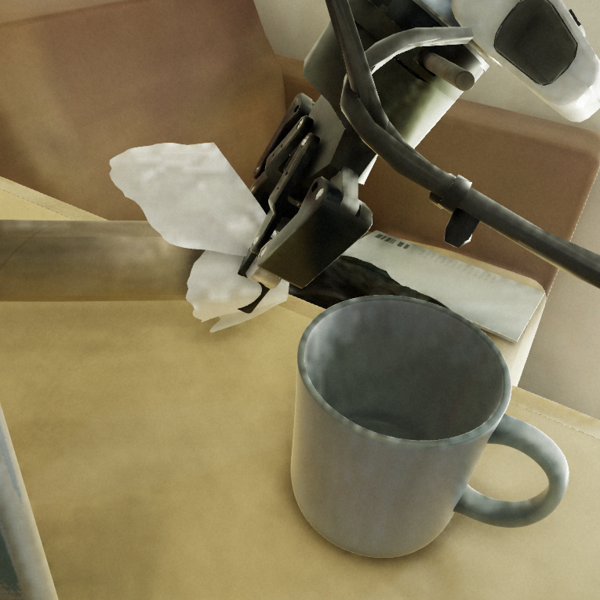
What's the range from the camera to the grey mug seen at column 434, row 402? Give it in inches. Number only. 11.4
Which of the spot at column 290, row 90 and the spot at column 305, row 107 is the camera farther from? spot at column 290, row 90
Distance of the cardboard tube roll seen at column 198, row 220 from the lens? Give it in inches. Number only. 12.0
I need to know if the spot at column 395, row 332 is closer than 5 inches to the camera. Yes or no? No
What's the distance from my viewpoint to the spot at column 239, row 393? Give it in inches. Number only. 12.9
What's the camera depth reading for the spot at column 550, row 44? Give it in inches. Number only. 8.6
